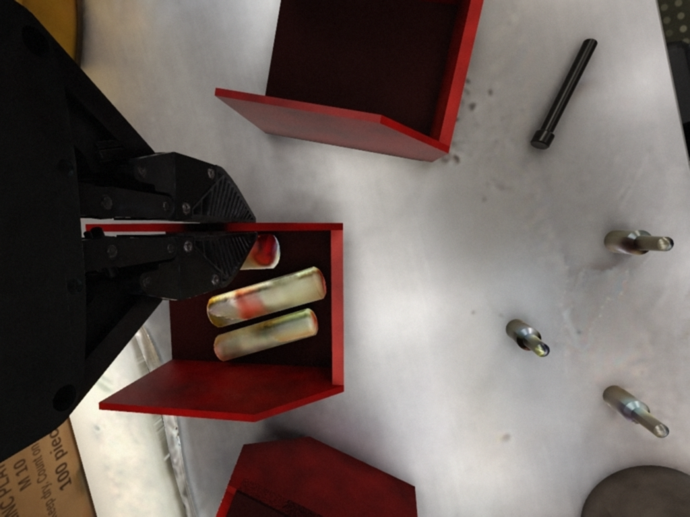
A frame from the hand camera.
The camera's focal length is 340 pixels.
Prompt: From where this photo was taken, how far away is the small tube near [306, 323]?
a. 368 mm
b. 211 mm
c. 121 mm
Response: b

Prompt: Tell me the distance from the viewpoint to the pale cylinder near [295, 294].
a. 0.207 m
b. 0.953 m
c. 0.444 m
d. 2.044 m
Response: a

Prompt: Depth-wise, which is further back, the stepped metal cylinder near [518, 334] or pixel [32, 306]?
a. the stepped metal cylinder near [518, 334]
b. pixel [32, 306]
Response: a

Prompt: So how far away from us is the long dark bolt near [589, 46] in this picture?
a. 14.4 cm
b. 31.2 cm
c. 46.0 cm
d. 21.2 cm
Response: d

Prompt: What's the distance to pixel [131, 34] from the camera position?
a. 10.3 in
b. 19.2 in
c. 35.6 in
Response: a

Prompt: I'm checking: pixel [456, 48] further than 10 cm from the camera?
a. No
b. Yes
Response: b

